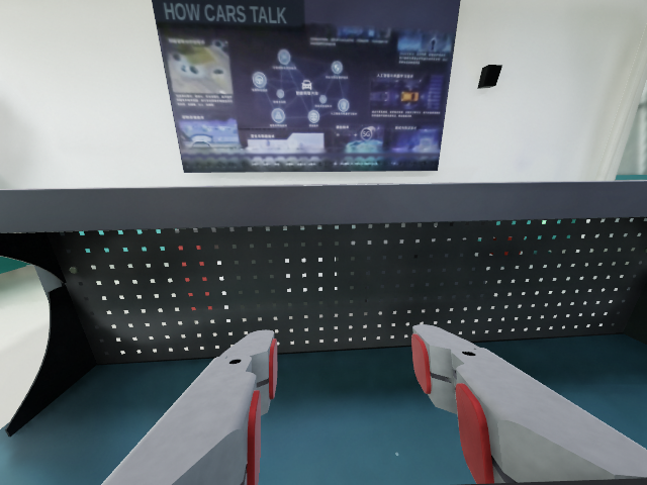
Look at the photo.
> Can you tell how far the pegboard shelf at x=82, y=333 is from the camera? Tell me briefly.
The pegboard shelf at x=82, y=333 sits 48.1 centimetres from the camera.
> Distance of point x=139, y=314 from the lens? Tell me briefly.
The distance from the camera to point x=139, y=314 is 48.2 centimetres.
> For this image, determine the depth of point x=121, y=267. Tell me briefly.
Seen from the camera, point x=121, y=267 lies at a depth of 44.8 centimetres.
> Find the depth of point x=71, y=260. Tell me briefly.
Seen from the camera, point x=71, y=260 lies at a depth of 43.7 centimetres.
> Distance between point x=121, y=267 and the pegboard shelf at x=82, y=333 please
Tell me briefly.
Going straight from point x=121, y=267 to the pegboard shelf at x=82, y=333 covers 20.3 centimetres.
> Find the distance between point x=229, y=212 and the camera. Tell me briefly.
The range from the camera to point x=229, y=212 is 21.2 centimetres.
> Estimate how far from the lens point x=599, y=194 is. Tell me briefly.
The camera sees point x=599, y=194 at a depth of 23.4 centimetres.
